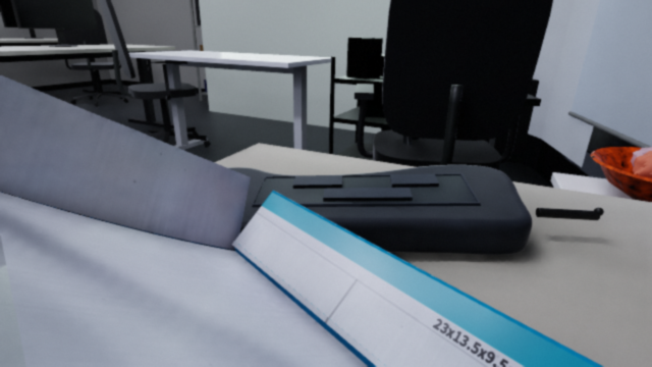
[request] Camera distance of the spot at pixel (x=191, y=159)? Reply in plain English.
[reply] Its depth is about 0.173 metres.
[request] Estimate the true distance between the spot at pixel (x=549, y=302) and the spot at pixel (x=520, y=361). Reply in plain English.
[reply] Around 0.089 metres, point to point.
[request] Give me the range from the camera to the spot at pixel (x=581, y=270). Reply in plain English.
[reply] Maybe 0.206 metres.
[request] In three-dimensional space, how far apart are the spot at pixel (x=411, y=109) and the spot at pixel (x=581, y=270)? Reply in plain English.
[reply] Around 1.101 metres.
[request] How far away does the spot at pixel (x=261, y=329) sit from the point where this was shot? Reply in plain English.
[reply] 0.114 metres or so.
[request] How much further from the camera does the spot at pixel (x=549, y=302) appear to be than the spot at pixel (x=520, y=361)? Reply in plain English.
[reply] 0.073 metres farther.
